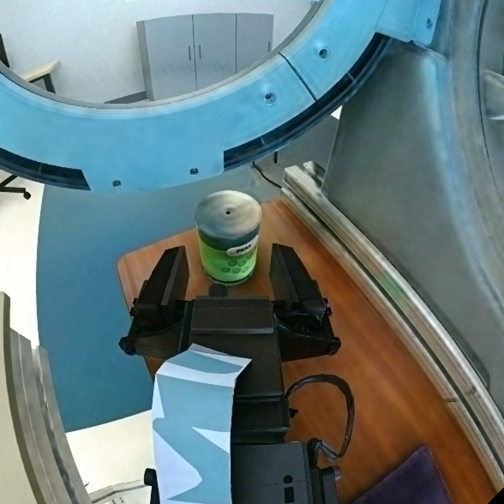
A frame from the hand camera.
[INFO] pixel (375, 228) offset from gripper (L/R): Right: 4 in.
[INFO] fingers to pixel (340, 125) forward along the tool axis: 2 in.
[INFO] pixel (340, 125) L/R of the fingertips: Right.
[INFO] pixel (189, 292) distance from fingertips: 2 in.
